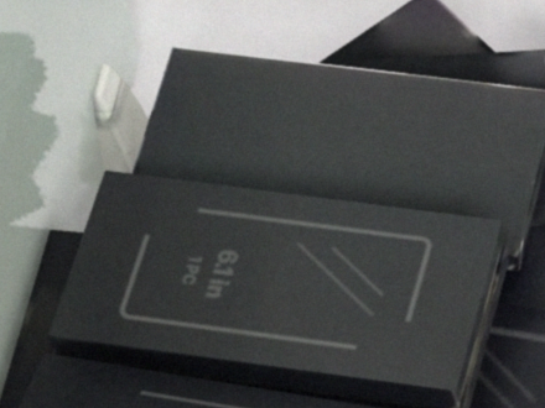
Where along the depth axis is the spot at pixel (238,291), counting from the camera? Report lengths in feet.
5.6
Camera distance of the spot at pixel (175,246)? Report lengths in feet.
5.6
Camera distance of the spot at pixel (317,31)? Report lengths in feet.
6.2
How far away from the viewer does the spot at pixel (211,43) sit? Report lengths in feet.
6.3
